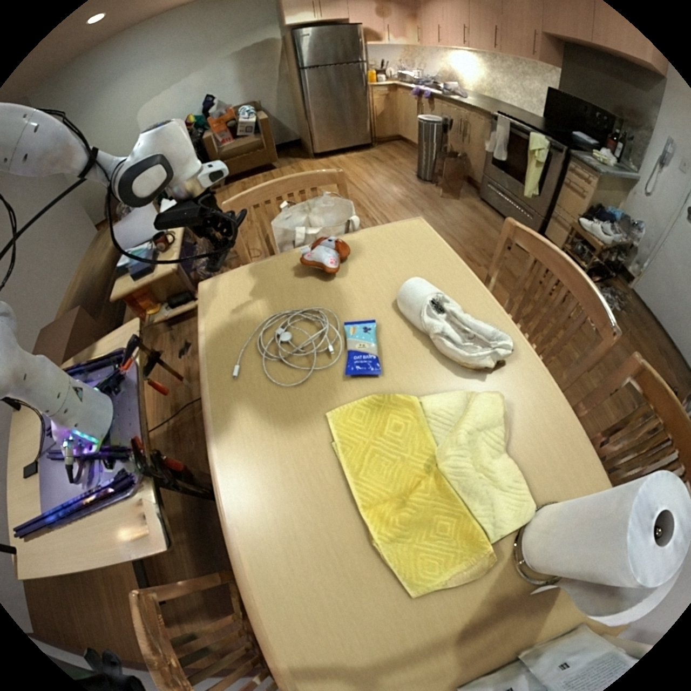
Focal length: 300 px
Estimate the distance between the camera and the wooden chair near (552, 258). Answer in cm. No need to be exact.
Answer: 65cm
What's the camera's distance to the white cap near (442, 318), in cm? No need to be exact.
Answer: 61cm
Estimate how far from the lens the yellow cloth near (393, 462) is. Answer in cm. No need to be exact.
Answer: 49cm
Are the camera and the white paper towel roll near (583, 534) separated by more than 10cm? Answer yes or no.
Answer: Yes
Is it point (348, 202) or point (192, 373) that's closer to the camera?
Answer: Point (348, 202)
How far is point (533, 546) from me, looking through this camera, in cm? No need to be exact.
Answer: 34cm
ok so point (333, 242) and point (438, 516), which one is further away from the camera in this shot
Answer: Point (333, 242)
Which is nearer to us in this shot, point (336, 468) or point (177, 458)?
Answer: Point (336, 468)
